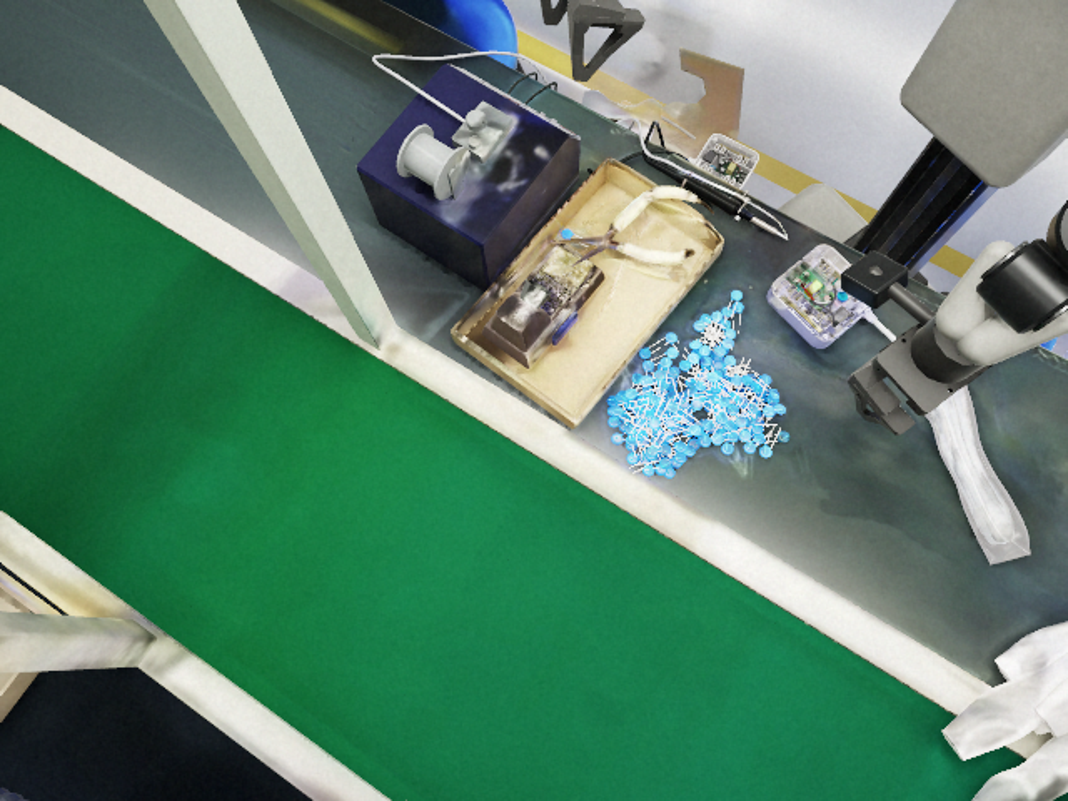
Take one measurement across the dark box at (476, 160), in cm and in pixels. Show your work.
Actual span ≈ 21.5 cm
Edges: (412, 246), (520, 102)
Span in the image = √((520 - 412)² + (246 - 102)²) = 180 px
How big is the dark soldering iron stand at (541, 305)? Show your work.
Actual span ≈ 13.5 cm
Edges: (504, 350), (576, 265)
Span in the image = √((576 - 504)² + (350 - 265)²) = 111 px
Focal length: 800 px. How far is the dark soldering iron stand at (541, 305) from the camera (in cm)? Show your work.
Distance = focal length · actual span / span in the image = 800 · 13.5 / 111 = 97.3 cm
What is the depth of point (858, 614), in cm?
86.6
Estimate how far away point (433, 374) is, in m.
0.957
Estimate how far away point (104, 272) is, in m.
1.019
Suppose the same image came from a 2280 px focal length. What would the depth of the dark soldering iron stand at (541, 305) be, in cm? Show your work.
Distance = focal length · actual span / span in the image = 2280 · 13.5 / 111 = 277.3 cm
